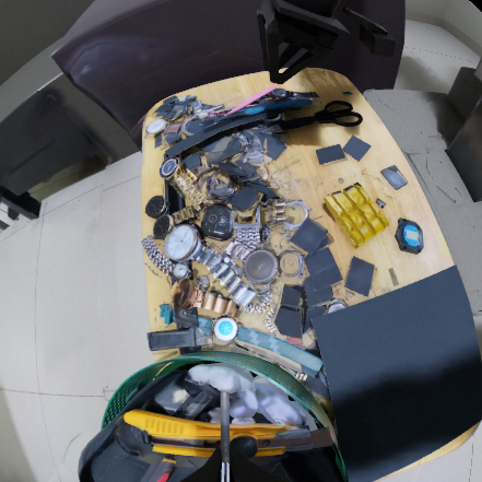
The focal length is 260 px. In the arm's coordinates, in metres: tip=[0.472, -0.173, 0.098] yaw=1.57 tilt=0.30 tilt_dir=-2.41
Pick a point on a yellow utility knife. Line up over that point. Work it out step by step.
Yellow utility knife: at (204, 437)
Where the gripper would land: (242, 416)
Error right in the picture ~ -0.031 m
Error up in the picture ~ -0.019 m
Picture right, in the arm's axes = (cos(yaw), sin(yaw)) = (cos(1.57), sin(1.57)) = (0.001, 1.000)
Picture up, in the arm's axes = (-sin(yaw), cos(yaw)) = (-1.000, 0.001)
Move = error right * picture right + error up * picture up = -0.031 * (0.001, 1.000) + (-0.019) * (-1.000, 0.001) = (0.019, -0.031) m
Target = tip + move = (0.472, -0.173) + (0.019, -0.031) = (0.491, -0.204) m
Distance to move = sqrt(0.019**2 + (-0.031)**2) = 0.036 m
Lined up before the move (within 0.02 m)? 0.036 >= 0.02, so no
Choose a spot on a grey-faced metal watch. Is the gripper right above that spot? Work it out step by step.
Grey-faced metal watch: at (262, 261)
Where the gripper would land: (242, 416)
Error right in the picture ~ 0.019 m
Error up in the picture ~ 0.161 m
Picture right, in the arm's axes = (cos(yaw), sin(yaw)) = (cos(1.57), sin(1.57)) = (0.001, 1.000)
Picture up, in the arm's axes = (-sin(yaw), cos(yaw)) = (-1.000, 0.001)
Move = error right * picture right + error up * picture up = 0.019 * (0.001, 1.000) + 0.161 * (-1.000, 0.001) = (-0.161, 0.019) m
Target = tip + move = (0.472, -0.173) + (-0.161, 0.019) = (0.311, -0.154) m
Distance to move = sqrt((-0.161)**2 + 0.019**2) = 0.162 m
Lined up (within 0.02 m)? 0.162 >= 0.02, so no
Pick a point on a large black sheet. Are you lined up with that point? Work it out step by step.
Large black sheet: at (389, 391)
Where the gripper would land: (242, 416)
Error right in the picture ~ 0.165 m
Error up in the picture ~ 0.001 m
Picture right, in the arm's axes = (cos(yaw), sin(yaw)) = (cos(1.57), sin(1.57)) = (0.001, 1.000)
Picture up, in the arm's axes = (-sin(yaw), cos(yaw)) = (-1.000, 0.001)
Move = error right * picture right + error up * picture up = 0.165 * (0.001, 1.000) + 0.001 * (-1.000, 0.001) = (-0.001, 0.165) m
Target = tip + move = (0.472, -0.173) + (-0.001, 0.165) = (0.471, -0.008) m
Distance to move = sqrt((-0.001)**2 + 0.165**2) = 0.165 m
Lined up (within 0.02 m)? 0.165 >= 0.02, so no
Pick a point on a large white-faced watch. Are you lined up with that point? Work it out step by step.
Large white-faced watch: at (178, 250)
Where the gripper would land: (242, 416)
Error right in the picture ~ -0.081 m
Error up in the picture ~ 0.178 m
Picture right, in the arm's axes = (cos(yaw), sin(yaw)) = (cos(1.57), sin(1.57)) = (0.001, 1.000)
Picture up, in the arm's axes = (-sin(yaw), cos(yaw)) = (-1.000, 0.001)
Move = error right * picture right + error up * picture up = -0.081 * (0.001, 1.000) + 0.178 * (-1.000, 0.001) = (-0.178, -0.081) m
Target = tip + move = (0.472, -0.173) + (-0.178, -0.081) = (0.294, -0.254) m
Distance to move = sqrt((-0.178)**2 + (-0.081)**2) = 0.196 m
Lined up (within 0.02 m)? 0.196 >= 0.02, so no
